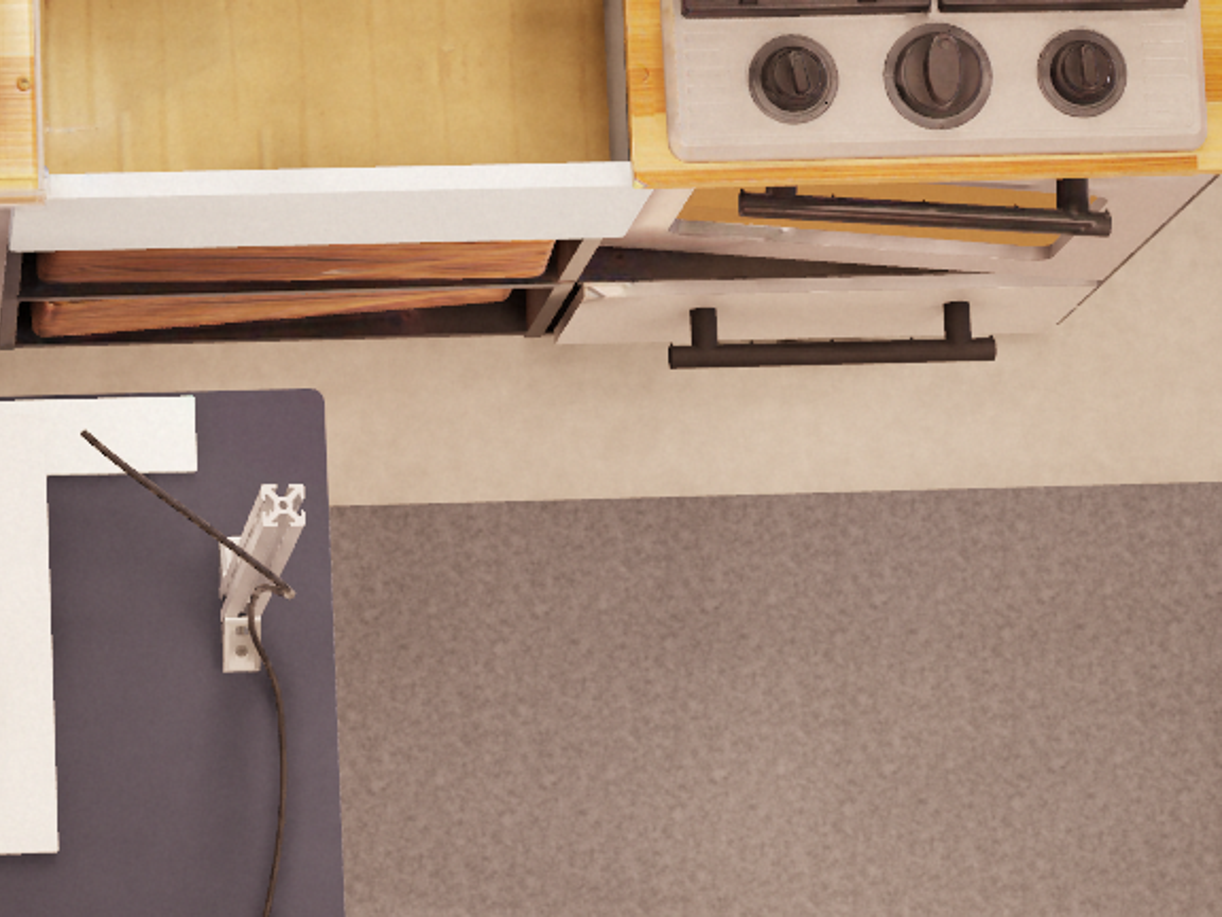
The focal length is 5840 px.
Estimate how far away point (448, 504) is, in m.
3.645
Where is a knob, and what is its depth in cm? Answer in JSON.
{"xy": [786, 81], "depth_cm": 313.4}
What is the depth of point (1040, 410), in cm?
369.0
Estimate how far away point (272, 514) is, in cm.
275.8
